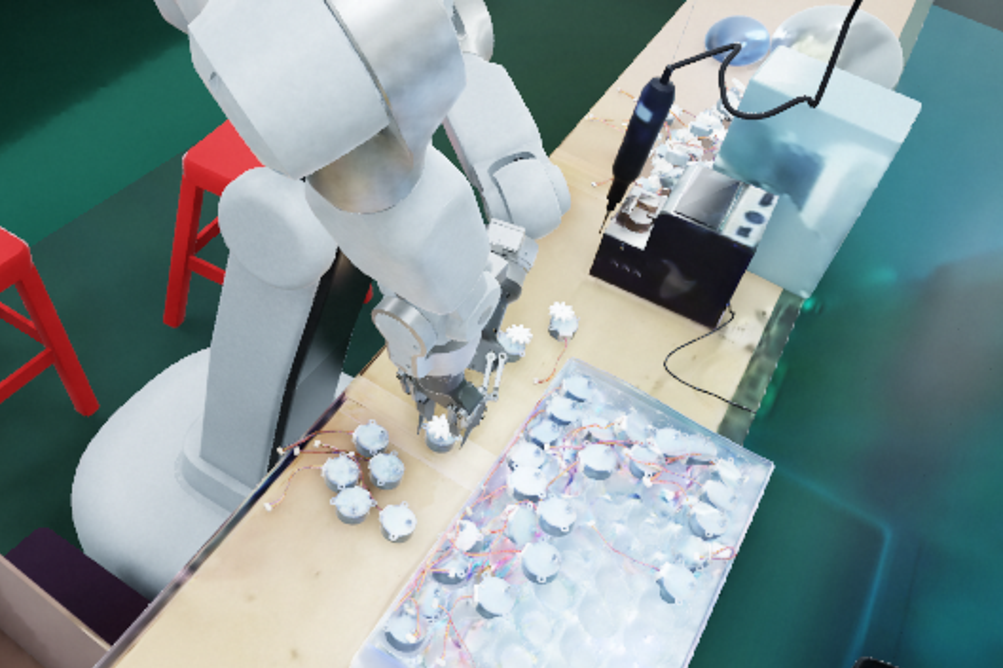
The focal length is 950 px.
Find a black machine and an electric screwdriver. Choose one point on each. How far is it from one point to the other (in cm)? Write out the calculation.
Black machine: pixel (672, 262), depth ≈ 125.4 cm
Electric screwdriver: pixel (630, 169), depth ≈ 125.0 cm
Difference across the image ≈ 13.4 cm
Depth difference = 125.4 - 125.0 = 0.4 cm
Distance = √(difference across the image² + depth difference²) = √(13.4² + 0.4²) = 13.4 cm
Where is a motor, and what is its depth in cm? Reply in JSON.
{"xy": [636, 429], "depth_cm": 103.9}
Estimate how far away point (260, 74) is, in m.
0.416
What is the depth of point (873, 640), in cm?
101.4
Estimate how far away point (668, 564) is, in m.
0.939
